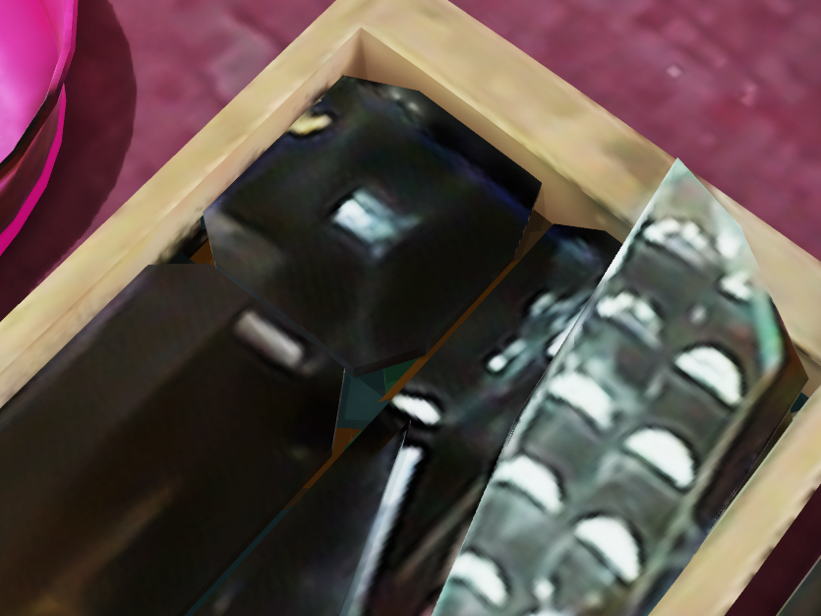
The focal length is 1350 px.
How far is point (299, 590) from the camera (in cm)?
16.6
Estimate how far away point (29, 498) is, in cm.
17.6
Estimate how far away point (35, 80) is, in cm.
23.9
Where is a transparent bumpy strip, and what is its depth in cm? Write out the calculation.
Position in the image: (627, 427)
Edges: (497, 460), (680, 573)
Size in pixels = sqrt((680 - 497)^2 + (573 - 460)^2) = 215 px
True size: about 2.6 cm
Distance = focal length * true size / size in pixels = 1350 * 2.6 / 215 = 16.3 cm
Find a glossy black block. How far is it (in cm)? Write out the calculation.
Position in the image: (335, 222)
Edges: (274, 142), (474, 301)
Size in pixels = sqrt((474 - 274)^2 + (301 - 142)^2) = 256 px
True size: about 3.8 cm
Distance = focal length * true size / size in pixels = 1350 * 3.8 / 256 = 20.0 cm
